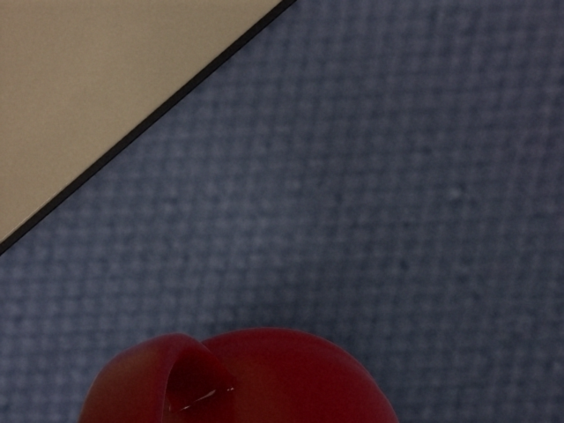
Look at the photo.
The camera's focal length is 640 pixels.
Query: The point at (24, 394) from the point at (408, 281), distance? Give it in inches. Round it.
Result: 4
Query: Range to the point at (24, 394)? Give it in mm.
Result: 180
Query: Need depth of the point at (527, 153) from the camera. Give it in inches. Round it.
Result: 7
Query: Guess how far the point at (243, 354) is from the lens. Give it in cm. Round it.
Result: 13
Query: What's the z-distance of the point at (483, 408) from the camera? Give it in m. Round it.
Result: 0.18
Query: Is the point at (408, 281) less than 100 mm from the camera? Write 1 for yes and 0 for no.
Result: 0
